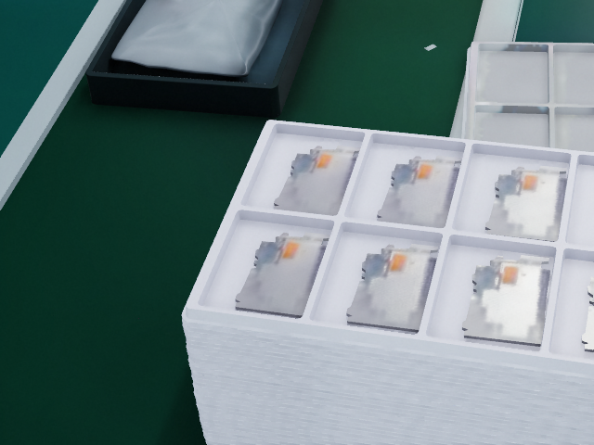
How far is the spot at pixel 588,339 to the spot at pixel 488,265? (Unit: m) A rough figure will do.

0.1 metres

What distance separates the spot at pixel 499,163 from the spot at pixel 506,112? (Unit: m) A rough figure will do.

0.3 metres

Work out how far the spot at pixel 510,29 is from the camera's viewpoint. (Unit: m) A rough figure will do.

1.4 metres

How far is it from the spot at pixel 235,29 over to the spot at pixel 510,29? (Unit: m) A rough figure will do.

0.3 metres

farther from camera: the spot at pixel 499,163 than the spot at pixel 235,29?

nope

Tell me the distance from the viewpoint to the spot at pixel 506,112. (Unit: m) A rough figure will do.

1.3 metres

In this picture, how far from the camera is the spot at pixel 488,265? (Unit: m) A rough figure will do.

0.9 metres

